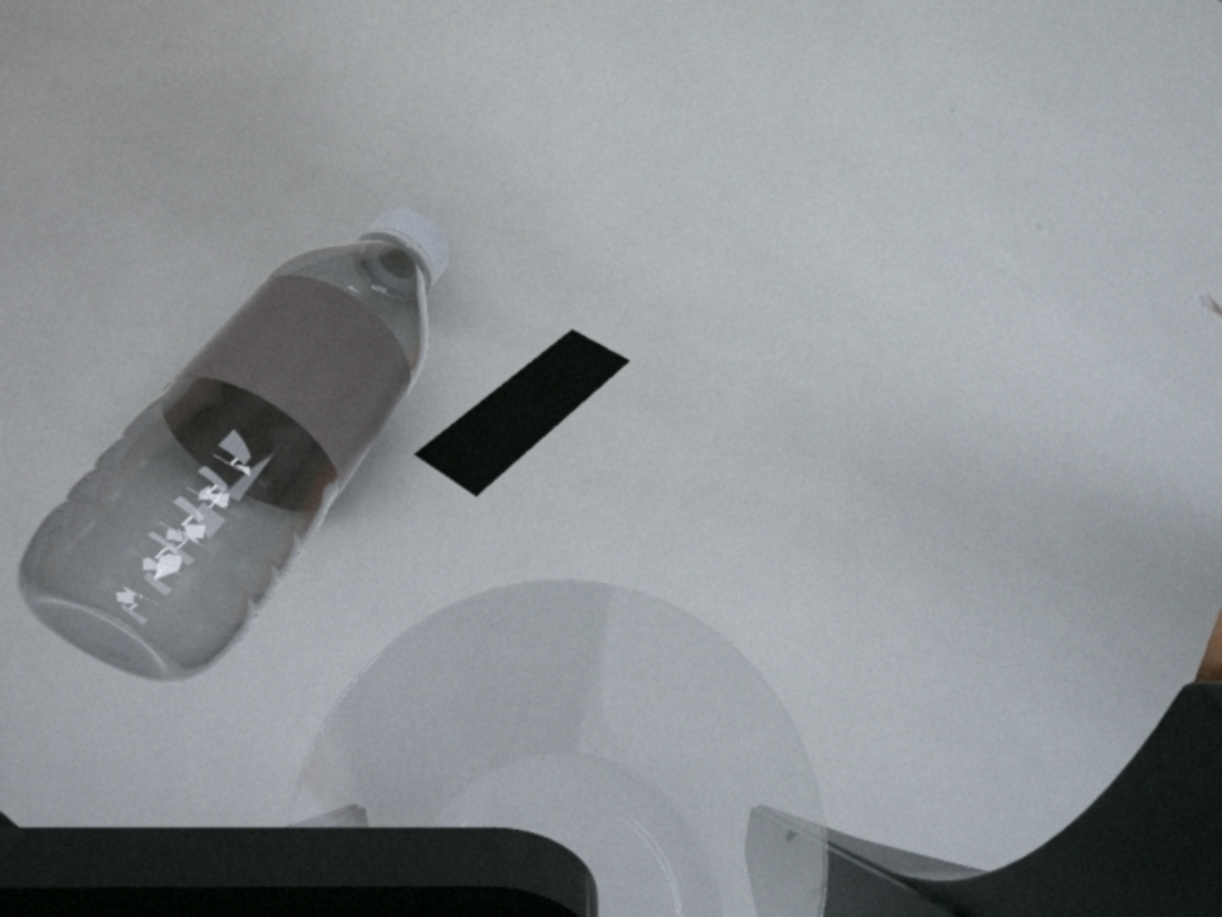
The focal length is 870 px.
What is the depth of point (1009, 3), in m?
0.558
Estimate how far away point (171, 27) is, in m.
0.472
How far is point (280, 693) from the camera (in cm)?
24.1
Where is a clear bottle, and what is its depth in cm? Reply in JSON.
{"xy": [204, 526], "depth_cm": 21.3}
